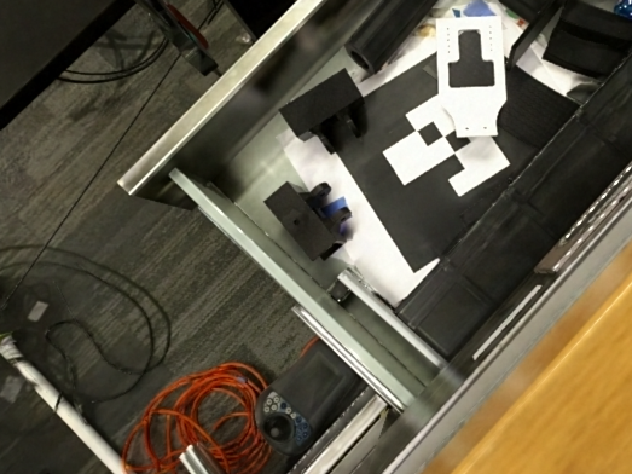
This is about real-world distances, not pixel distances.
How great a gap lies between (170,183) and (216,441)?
3.239ft

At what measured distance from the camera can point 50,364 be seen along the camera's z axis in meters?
1.370

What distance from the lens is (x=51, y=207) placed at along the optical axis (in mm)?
1419

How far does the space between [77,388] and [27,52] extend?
1.138 meters

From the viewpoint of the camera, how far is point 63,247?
139.5cm

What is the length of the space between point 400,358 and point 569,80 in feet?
1.118

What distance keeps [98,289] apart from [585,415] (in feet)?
4.546

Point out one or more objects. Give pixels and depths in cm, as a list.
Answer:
- drawer [520,301]: 24.8 cm
- black tube [405,9]: 39.0 cm

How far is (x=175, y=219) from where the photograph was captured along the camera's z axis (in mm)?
1301

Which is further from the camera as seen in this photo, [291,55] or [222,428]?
[222,428]

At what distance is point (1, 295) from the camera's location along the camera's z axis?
1401mm

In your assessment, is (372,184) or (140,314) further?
(140,314)

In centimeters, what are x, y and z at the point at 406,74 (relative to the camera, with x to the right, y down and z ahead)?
(10.3, -17.2, 41.3)

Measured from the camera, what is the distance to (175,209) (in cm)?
130.4

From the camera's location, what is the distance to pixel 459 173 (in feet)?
1.265

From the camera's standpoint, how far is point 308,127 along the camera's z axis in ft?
1.330

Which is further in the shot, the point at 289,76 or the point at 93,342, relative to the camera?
the point at 93,342

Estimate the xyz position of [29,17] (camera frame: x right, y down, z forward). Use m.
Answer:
(-0.223, -0.186, 0.434)
